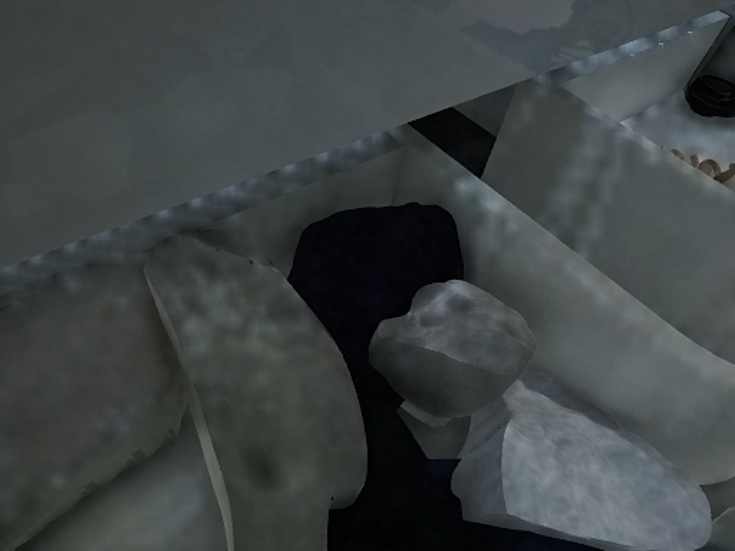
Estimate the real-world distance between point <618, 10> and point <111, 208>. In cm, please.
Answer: 22.1 centimetres.
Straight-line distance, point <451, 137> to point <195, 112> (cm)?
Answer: 55.5 centimetres.
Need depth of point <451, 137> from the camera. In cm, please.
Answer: 64.3 centimetres.
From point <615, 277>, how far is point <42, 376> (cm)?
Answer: 29.0 centimetres.
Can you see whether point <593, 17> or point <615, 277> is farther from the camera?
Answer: Point <615, 277>.
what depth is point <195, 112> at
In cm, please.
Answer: 12.4 centimetres.
